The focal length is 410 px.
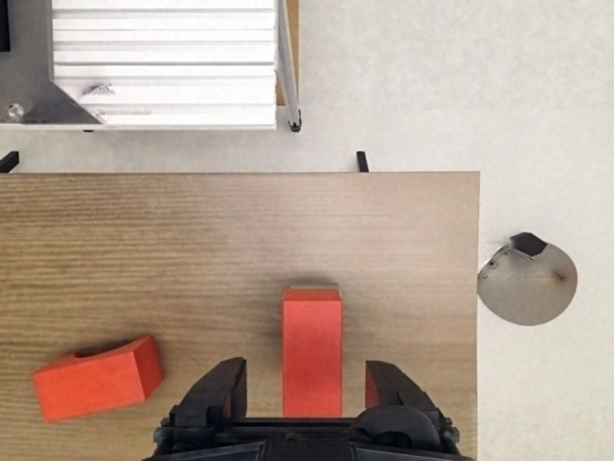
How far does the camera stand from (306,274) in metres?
0.26

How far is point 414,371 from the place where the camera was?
0.875 feet

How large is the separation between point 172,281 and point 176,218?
0.135ft

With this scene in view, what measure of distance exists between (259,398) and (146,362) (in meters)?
0.08

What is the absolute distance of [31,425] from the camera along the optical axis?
27.1cm

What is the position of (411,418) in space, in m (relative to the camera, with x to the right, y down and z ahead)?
(0.032, 0.057, 0.125)

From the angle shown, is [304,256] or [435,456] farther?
[304,256]

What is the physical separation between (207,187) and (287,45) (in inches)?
10.47

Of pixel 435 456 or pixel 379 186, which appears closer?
pixel 435 456

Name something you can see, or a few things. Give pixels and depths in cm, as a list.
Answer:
- red arch (111, 378): 23.6 cm

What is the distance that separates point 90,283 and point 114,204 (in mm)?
54

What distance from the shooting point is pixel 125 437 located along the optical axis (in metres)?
0.27

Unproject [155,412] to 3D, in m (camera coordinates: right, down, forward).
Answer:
(-0.099, 0.119, 0.270)

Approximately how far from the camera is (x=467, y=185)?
260 millimetres

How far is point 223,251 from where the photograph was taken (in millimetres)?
264

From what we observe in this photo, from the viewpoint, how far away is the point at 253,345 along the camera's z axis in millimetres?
267

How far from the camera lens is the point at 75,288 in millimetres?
266

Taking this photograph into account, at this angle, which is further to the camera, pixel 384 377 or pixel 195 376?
pixel 195 376
